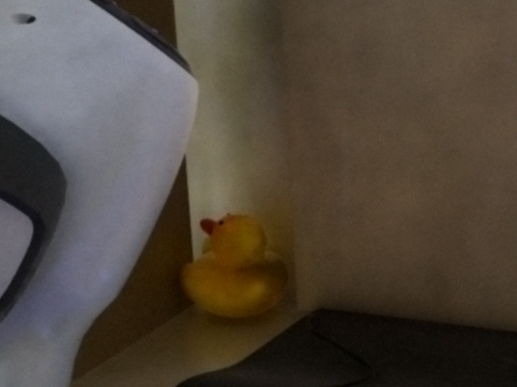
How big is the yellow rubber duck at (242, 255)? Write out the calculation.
True size: about 7.9 cm
Endpoints: (218, 315), (257, 220)
Size in the image = sqrt((257 - 218)^2 + (315 - 220)^2) = 103 px
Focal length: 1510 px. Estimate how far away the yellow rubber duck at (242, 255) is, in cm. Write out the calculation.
Depth = focal length * true size / size in the image = 1510 * 7.9 / 103 = 115.8 cm
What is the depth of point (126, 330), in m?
1.12
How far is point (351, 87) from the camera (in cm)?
110.3
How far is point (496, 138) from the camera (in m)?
1.06
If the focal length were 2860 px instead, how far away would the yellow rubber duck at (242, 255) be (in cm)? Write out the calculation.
Depth = focal length * true size / size in the image = 2860 * 7.9 / 103 = 219.4 cm
